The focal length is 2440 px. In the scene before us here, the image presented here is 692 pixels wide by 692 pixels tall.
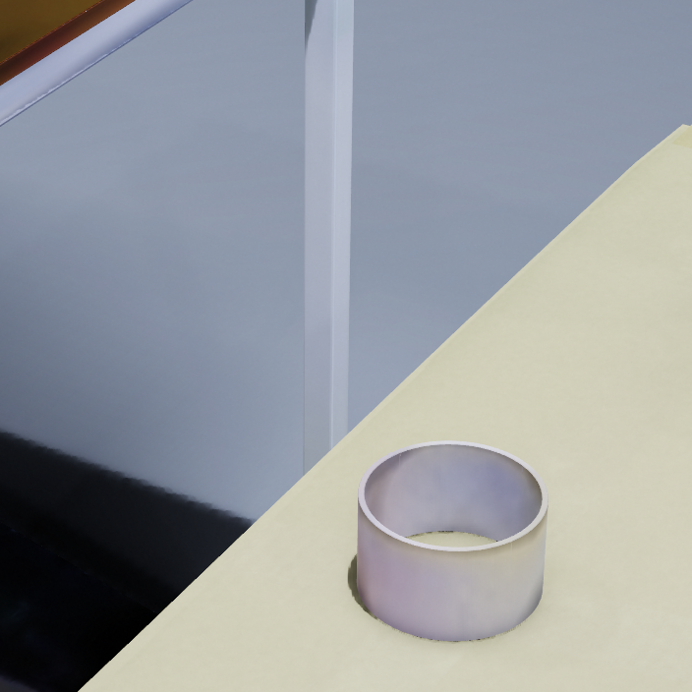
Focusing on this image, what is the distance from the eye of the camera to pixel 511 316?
127.3cm

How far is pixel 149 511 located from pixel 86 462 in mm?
117

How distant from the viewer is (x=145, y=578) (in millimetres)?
2476

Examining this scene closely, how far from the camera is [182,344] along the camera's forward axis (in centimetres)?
285.9

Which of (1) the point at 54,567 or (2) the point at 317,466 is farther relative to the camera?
(1) the point at 54,567

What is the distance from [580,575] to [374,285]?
1905 mm

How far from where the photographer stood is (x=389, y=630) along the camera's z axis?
1.05 meters

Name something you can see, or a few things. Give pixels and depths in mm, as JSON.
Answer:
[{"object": "pale hollow cylinder", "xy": [492, 602], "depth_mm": 1036}]

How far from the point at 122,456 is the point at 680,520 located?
1592mm

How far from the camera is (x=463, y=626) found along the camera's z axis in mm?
1038

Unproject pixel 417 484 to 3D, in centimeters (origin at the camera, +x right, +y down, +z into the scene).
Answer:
(3.2, 6.2, 109.3)

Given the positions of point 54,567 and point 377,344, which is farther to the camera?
point 377,344

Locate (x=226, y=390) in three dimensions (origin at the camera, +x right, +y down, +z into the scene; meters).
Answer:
(-0.136, 0.051, 2.775)

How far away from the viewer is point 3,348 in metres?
2.85

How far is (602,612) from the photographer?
1.06 meters

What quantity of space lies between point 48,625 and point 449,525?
4.143ft

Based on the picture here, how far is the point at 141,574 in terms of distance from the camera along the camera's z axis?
248.1 centimetres

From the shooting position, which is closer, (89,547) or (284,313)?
(89,547)
